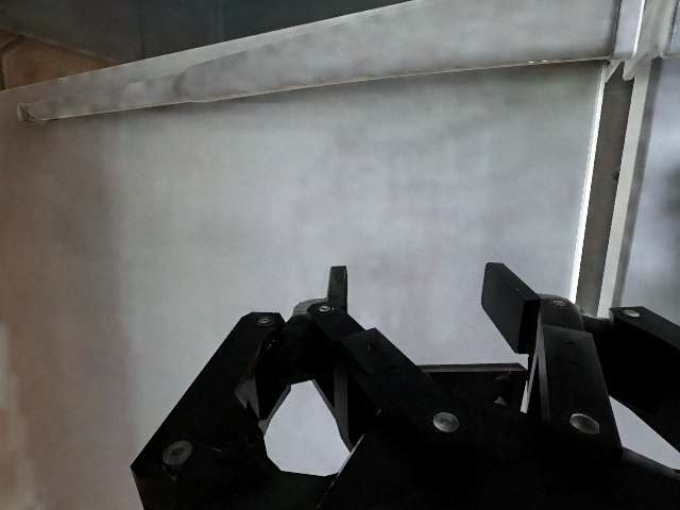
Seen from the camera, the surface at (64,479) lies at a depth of 510 millimetres.
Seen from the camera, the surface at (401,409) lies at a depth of 72 millimetres.
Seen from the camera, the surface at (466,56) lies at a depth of 159 millimetres.
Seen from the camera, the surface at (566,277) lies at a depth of 190 millimetres.
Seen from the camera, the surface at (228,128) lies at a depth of 275 millimetres.
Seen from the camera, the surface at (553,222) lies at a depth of 189 millimetres.
